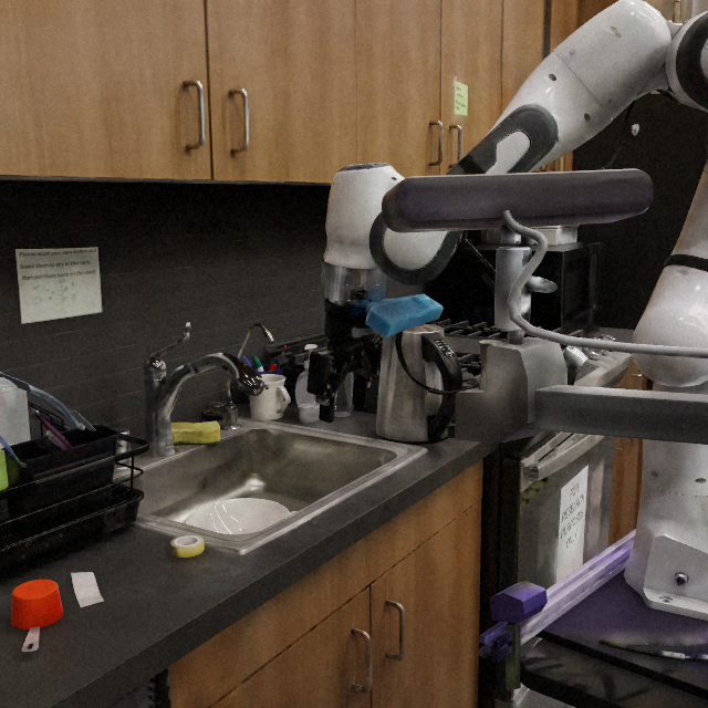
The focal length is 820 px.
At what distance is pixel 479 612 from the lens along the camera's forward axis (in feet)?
5.822

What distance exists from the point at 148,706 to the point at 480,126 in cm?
177.1

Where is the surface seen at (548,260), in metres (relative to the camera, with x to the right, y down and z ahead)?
(0.578, -0.278, 2.442)

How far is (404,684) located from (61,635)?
2.507 feet

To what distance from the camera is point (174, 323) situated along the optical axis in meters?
1.733

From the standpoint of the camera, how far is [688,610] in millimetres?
1003

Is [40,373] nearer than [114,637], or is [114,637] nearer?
[114,637]

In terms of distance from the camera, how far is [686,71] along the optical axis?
87.2cm

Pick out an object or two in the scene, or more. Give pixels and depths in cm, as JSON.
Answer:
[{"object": "yellow tape roll", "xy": [193, 545], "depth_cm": 110.5}, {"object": "black dish rack", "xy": [86, 530], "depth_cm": 112.0}]

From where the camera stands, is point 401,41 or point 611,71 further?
point 401,41

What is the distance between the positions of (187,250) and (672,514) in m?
1.122

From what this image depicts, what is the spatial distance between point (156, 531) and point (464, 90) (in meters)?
1.448

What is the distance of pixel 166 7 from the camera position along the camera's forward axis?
1.243 metres

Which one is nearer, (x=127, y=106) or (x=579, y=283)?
(x=127, y=106)

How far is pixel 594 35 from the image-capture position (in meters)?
0.927

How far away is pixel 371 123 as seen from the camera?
1766 mm

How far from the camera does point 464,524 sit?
165.3 cm

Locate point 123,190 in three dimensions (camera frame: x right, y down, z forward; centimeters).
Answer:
(-44.5, -31.5, 158.4)
